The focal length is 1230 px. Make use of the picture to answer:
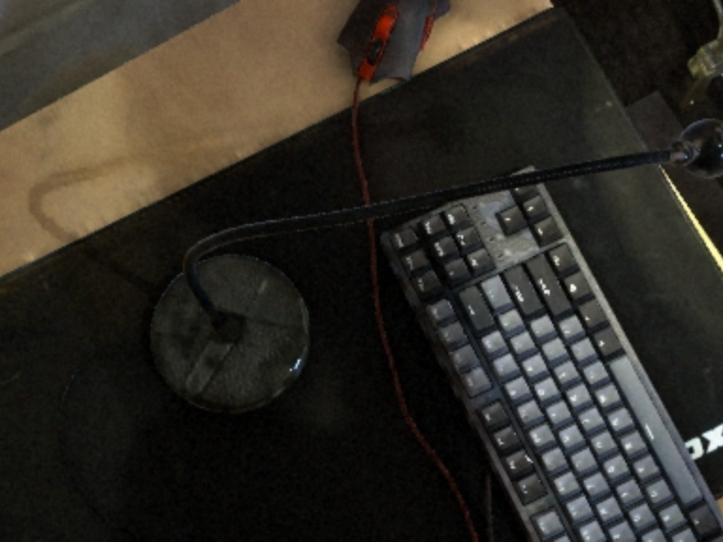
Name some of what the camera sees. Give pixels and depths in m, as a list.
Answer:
- black gooseneck stand (236, 335): 0.929 m

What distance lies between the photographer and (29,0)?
1468 mm

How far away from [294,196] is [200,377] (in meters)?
0.163

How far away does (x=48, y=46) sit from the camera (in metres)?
1.573

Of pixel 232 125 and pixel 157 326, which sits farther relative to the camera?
pixel 232 125

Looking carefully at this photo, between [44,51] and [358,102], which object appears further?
[44,51]

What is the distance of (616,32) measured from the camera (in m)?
1.820

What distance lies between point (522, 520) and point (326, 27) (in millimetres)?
430

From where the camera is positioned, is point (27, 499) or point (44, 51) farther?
point (44, 51)

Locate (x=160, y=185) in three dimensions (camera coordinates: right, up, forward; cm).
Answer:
(-16.1, 6.9, 99.6)

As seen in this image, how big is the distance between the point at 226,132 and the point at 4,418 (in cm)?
28.4

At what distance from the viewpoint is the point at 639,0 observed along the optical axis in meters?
1.829

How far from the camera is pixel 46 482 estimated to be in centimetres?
93.8

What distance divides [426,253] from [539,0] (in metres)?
0.241

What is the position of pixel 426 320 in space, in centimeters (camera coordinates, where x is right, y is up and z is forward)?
(4.9, -3.7, 91.8)

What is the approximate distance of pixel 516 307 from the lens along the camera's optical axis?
92.0 cm

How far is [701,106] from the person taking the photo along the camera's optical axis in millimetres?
1780

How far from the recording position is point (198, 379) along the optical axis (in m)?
0.927
